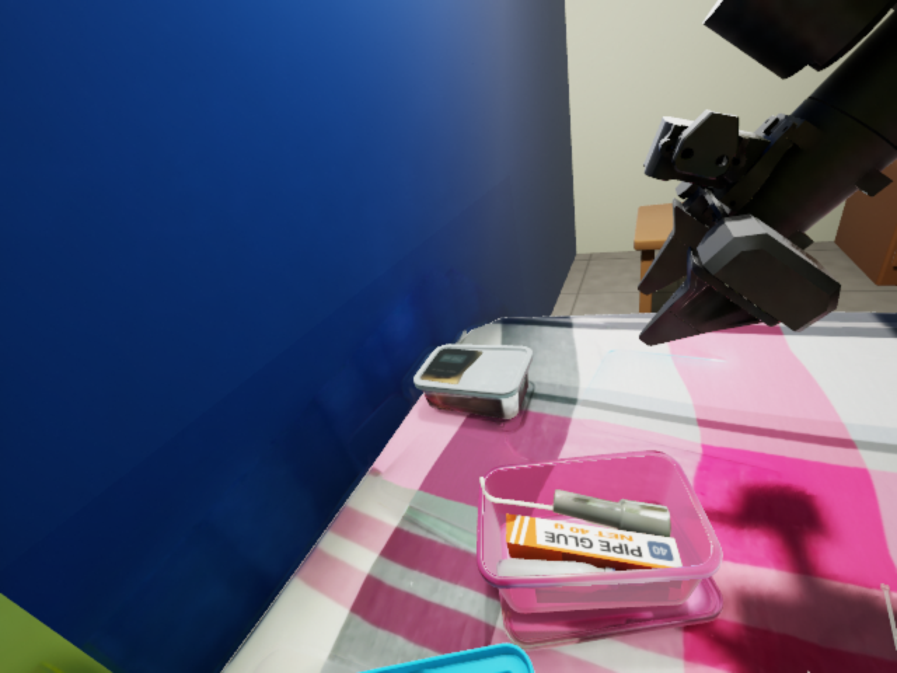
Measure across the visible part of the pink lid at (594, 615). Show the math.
Physical size ~ 17.9 cm
Opposite edges: (503, 622), (723, 606)
Size in the image = sqrt((723 - 503)**2 + (622 - 606)**2) = 221 px
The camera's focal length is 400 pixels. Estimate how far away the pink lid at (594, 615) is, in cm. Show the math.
Distance = focal length * physical size / size in the image = 400 * 17.9 / 221 = 32.4 cm
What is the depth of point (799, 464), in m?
0.415
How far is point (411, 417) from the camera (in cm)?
61.0
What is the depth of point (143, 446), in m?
0.320
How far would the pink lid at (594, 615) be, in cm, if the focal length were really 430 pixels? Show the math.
Distance = focal length * physical size / size in the image = 430 * 17.9 / 221 = 34.8 cm
